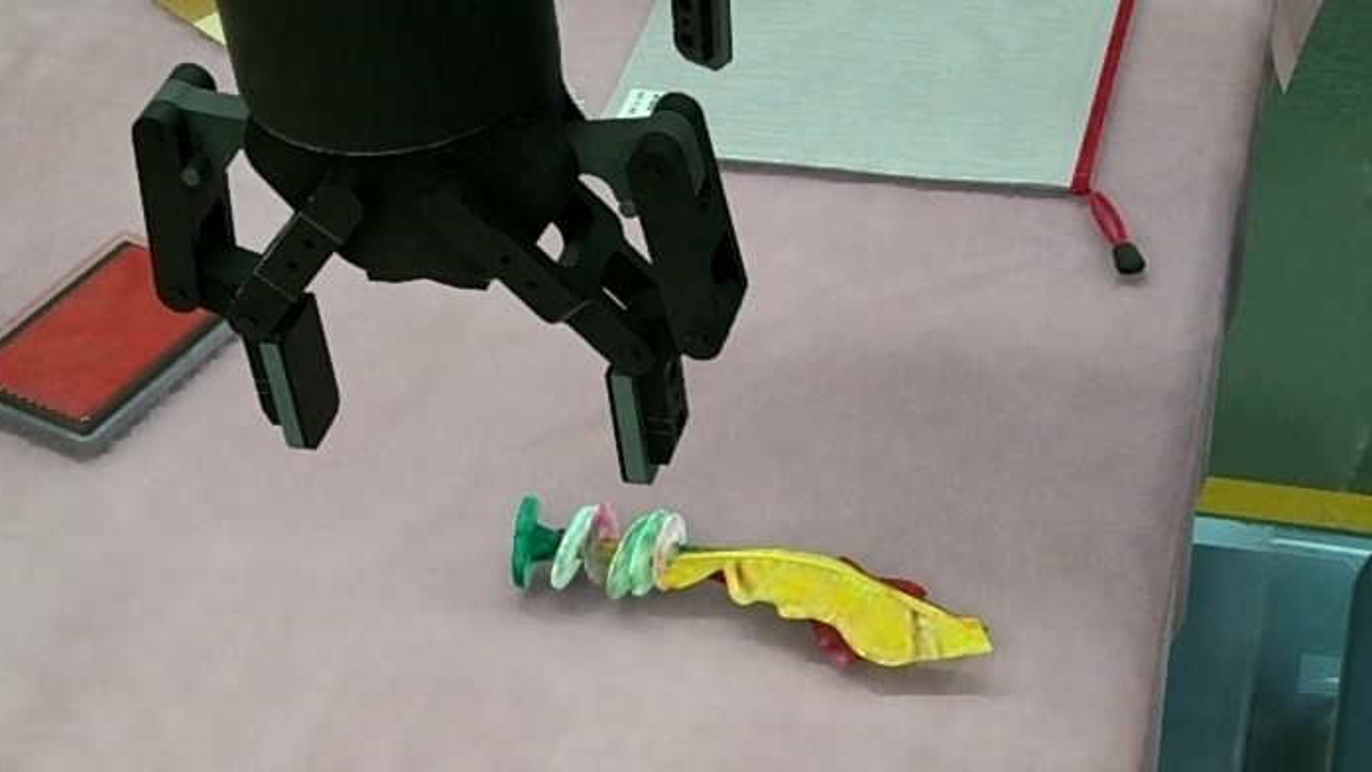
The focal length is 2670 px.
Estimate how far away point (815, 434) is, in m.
1.15
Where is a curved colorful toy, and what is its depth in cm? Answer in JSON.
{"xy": [823, 591], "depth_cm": 104.2}
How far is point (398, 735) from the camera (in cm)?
104.0
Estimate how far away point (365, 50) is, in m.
0.57
